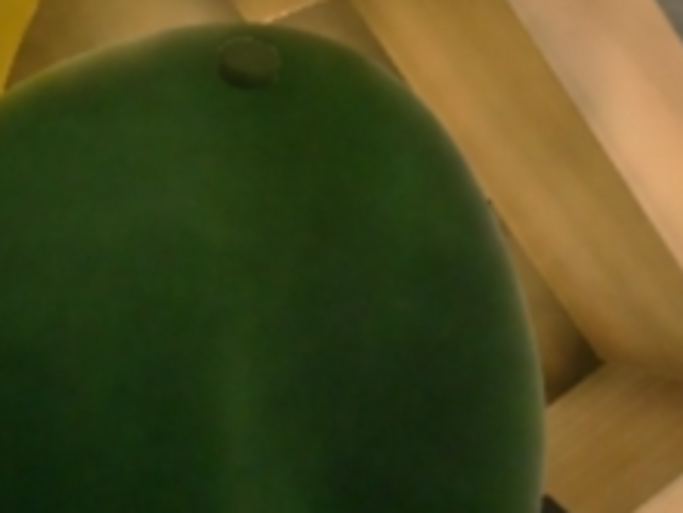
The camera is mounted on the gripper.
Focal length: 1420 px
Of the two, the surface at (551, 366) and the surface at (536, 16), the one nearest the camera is the surface at (536, 16).
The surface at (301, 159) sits 4 inches from the camera.
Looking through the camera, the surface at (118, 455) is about 4 inches away.
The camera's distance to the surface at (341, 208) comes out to 4 inches.
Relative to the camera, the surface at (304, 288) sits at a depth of 4 inches.
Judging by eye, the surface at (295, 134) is 4 inches from the camera.
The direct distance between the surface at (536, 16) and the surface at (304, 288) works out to 4 inches.
